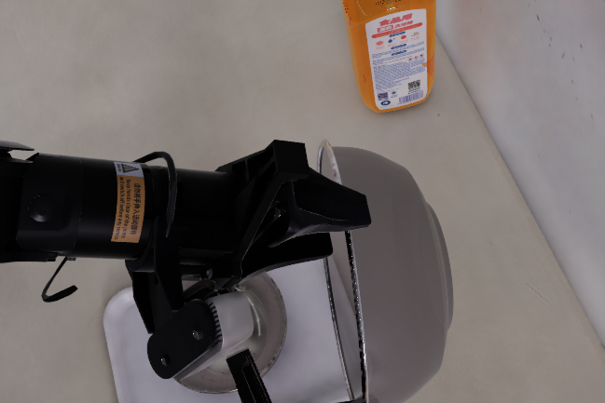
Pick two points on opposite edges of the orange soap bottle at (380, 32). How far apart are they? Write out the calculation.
Physical span ~ 9.2 cm
Endpoints: (347, 38), (436, 23)
Span in the image = sqrt((436 - 347)**2 + (38 - 23)**2) = 90 px
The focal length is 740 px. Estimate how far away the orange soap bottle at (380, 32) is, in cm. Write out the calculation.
Distance = focal length * physical span / span in the image = 740 * 9.2 / 90 = 75.6 cm
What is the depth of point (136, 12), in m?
1.032
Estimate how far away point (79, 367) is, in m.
0.811
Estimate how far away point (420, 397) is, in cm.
73.7
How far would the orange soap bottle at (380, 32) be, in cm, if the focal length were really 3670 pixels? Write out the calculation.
Distance = focal length * physical span / span in the image = 3670 * 9.2 / 90 = 375.2 cm
